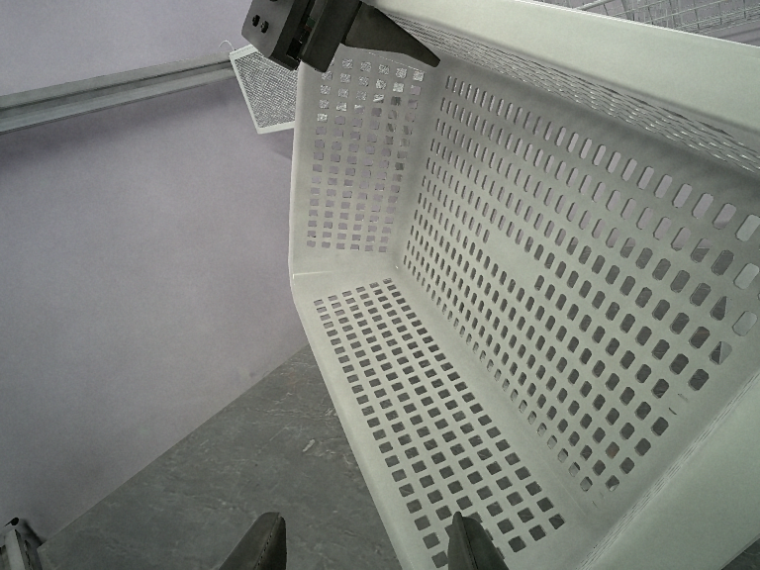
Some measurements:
1. Which side of the fingers is the white plastic basket @ (605, 69) on, and how far over (millimeters)?
right: 57 millimeters
2. Is the point at (455, 424) located at the right of the gripper, in this picture?
yes
3. How much more forward travel do the fingers need to be level with the white plastic basket @ (605, 69) (millimeters)?
56 millimeters
